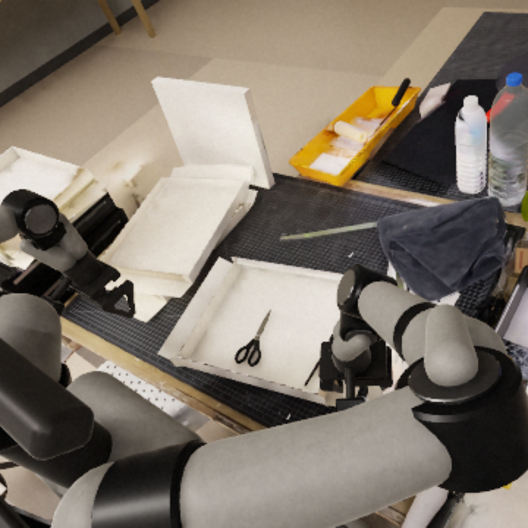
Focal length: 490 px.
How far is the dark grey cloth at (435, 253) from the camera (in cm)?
100.1
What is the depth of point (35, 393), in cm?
35.6
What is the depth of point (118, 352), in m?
1.050
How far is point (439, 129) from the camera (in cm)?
130.2
